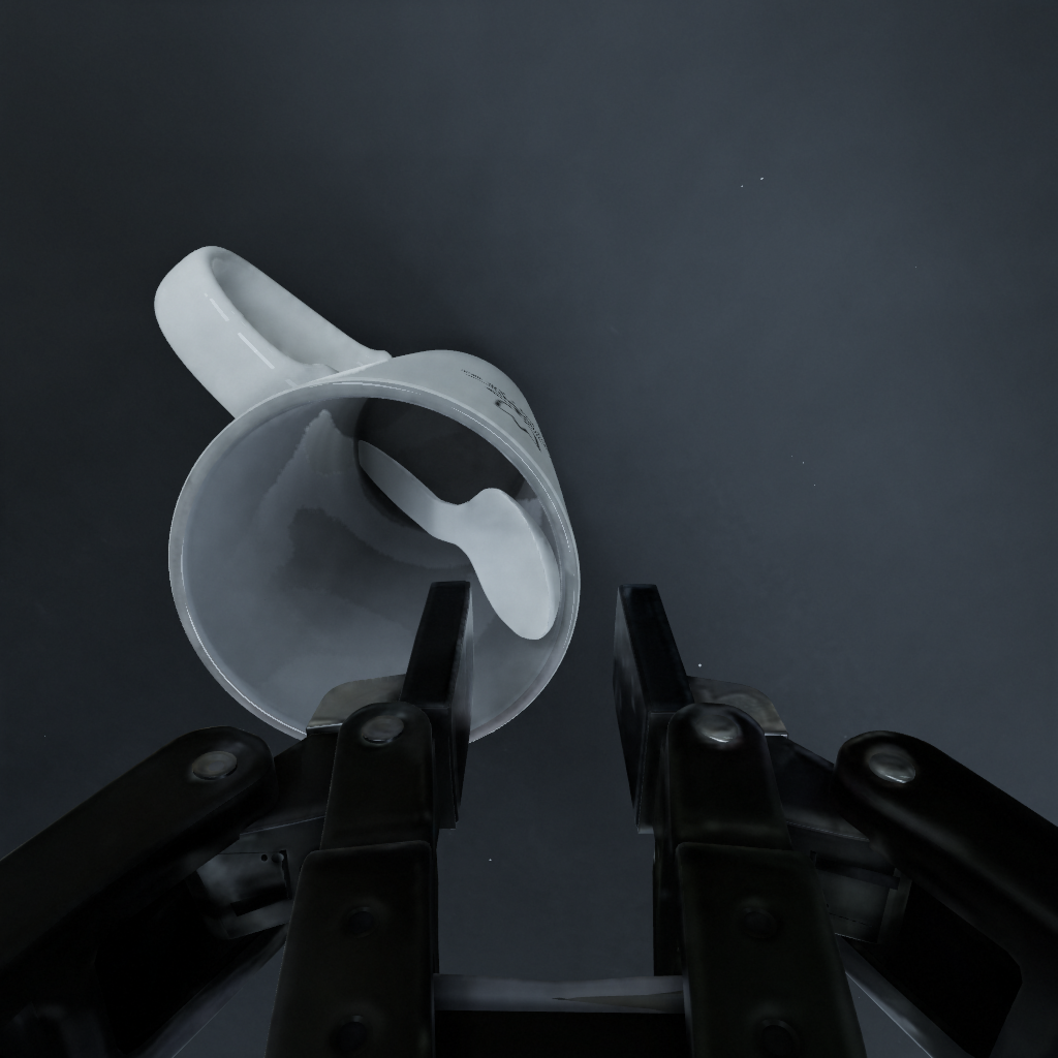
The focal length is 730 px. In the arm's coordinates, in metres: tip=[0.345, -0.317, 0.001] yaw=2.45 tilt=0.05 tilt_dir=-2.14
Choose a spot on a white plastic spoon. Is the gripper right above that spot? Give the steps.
White plastic spoon: pixel (520, 582)
Going straight down, the gripper lands at: (540, 560)
Gap right in the picture ≈ -0.006 m
Gap up in the picture ≈ -0.007 m
Picture right, in the arm's axes = (cos(yaw), sin(yaw)) = (cos(2.45), sin(2.45)) = (-0.770, 0.638)
Picture up, in the arm's axes = (-sin(yaw), cos(yaw)) = (-0.638, -0.770)
Move = gap right × picture right + gap up × picture up = -0.006 × (-0.770, 0.638) + (-0.007) × (-0.638, -0.770) = (0.009, 0.002) m
New position = tip + move = (0.345, -0.317) + (0.009, 0.002) = (0.354, -0.315) m
Length of the move = √(0.009² + 0.002²) = 0.009 m
Lined up (within 0.02 m)? 0.009 < 0.02, so yes
